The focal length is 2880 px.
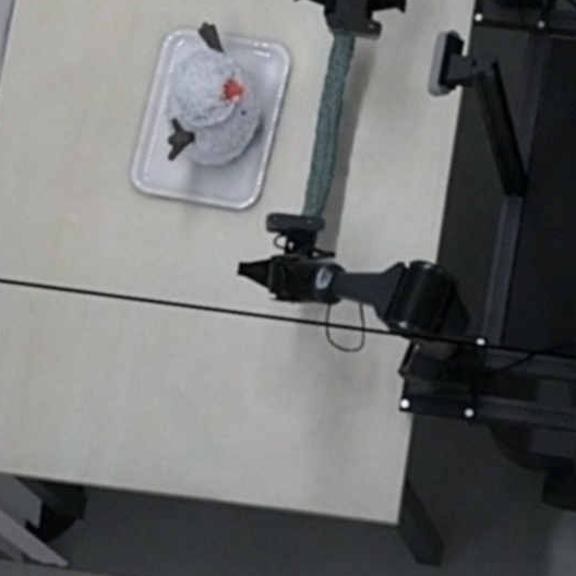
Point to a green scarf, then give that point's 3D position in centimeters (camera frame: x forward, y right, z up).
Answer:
(314, 183), at (420.1, 3.9, 15.2)

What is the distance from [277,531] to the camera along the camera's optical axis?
16.142ft

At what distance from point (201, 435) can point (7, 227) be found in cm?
44.8

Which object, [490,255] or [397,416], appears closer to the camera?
[397,416]

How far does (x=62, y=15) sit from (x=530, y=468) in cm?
111.3

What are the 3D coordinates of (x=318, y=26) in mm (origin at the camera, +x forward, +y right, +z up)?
(4360, 45, 396)

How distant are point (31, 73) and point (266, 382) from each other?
0.621 metres

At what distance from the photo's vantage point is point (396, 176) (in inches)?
168.37

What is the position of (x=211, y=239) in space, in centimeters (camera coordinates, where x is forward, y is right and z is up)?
(429.5, -11.5, 7.2)

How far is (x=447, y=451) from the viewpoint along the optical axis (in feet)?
16.115

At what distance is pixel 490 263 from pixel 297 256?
1.133 metres

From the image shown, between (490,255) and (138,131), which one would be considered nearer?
(138,131)

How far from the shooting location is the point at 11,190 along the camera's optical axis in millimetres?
4365

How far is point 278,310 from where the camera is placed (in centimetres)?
424.9

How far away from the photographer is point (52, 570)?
16.276 feet

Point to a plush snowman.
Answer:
(218, 118)

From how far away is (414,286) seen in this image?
3.722m

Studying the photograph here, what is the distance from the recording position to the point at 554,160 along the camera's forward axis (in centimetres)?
423.7
